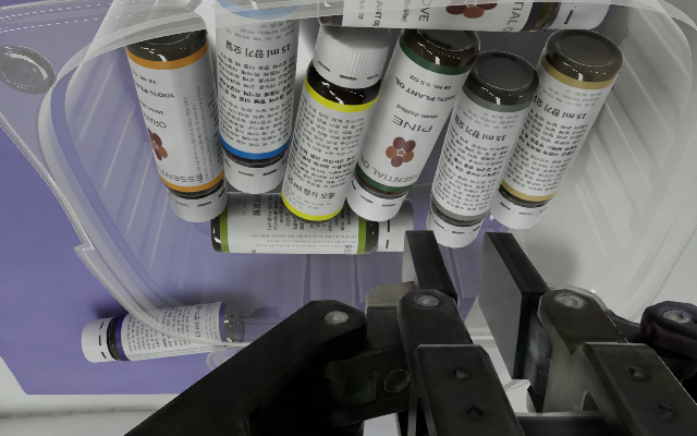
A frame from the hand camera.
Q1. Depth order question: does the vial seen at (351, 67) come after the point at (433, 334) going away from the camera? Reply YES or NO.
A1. YES

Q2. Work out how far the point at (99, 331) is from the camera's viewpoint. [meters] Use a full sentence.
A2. In this image, the depth of the point at (99, 331) is roughly 0.312 meters.

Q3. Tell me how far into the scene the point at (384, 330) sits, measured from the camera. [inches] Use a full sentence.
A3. The point at (384, 330) appears at a camera distance of 4.9 inches.

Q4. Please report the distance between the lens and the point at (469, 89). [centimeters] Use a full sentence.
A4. From the lens, the point at (469, 89) is about 19.7 centimeters away.

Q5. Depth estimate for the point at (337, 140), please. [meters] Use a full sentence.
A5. The z-distance from the camera to the point at (337, 140) is 0.201 meters.

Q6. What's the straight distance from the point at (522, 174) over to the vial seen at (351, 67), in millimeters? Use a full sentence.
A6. The point at (522, 174) and the vial seen at (351, 67) sit about 79 millimeters from each other.

